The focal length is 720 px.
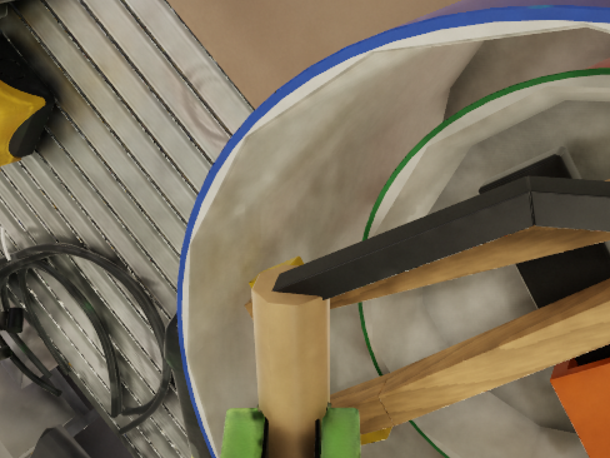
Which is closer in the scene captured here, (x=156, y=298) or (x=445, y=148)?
(x=445, y=148)

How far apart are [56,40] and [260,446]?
0.47 meters

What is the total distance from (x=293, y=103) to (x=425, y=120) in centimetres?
11.9

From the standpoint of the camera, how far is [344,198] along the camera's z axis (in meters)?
0.20

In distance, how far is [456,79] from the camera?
0.757ft

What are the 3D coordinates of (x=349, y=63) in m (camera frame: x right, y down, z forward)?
(0.007, -0.024, 0.105)

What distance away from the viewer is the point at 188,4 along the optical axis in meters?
0.29

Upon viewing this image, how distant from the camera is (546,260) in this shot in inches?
5.56

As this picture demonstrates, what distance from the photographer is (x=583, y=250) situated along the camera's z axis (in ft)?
0.45

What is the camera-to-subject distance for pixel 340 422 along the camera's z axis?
0.14 metres

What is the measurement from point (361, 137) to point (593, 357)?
0.258 feet

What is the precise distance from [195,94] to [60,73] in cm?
13.3

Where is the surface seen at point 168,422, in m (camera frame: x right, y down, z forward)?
(-0.124, 0.175, 0.654)

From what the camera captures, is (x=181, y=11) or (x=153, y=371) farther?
(x=153, y=371)

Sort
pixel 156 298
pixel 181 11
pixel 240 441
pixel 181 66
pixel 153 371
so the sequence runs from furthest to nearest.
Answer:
pixel 153 371 → pixel 156 298 → pixel 181 66 → pixel 181 11 → pixel 240 441

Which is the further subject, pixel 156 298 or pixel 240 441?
pixel 156 298

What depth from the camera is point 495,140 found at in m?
0.16

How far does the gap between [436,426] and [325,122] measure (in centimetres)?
7.8

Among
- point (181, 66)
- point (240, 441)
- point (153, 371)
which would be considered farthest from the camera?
point (153, 371)

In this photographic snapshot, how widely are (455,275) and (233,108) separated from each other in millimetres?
341

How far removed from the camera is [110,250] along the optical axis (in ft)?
1.96

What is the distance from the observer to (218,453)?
0.17 meters

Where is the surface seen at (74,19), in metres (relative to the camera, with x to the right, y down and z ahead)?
(-0.161, -0.147, 0.509)
